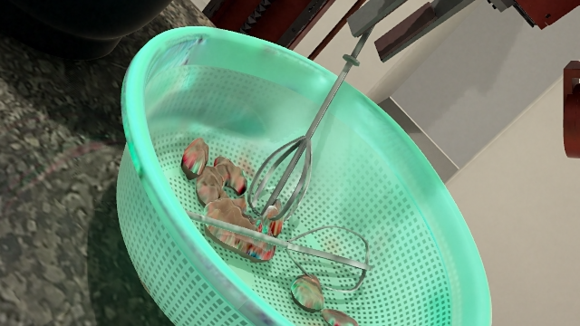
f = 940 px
How far is the metal beater at <304, 139> from me, looking through this camera? (Unit: mm)
Answer:
716 millimetres
How far is the spot at <214, 142> from me, looking through this camera? (Unit: mm)
Answer:
722 millimetres
How far is the spot at <129, 217> from me, looking through this camera? (Unit: mm)
Answer:
564 millimetres
How far is the spot at <232, 83> from me, looking through this camera? (Unit: mm)
Answer:
706 millimetres
How far is the spot at <464, 234> from me, looking through this camera? (Unit: mm)
Answer:
698 millimetres
How far is the spot at <476, 323> from me, looking through this camera? (Unit: mm)
Answer:
632 millimetres
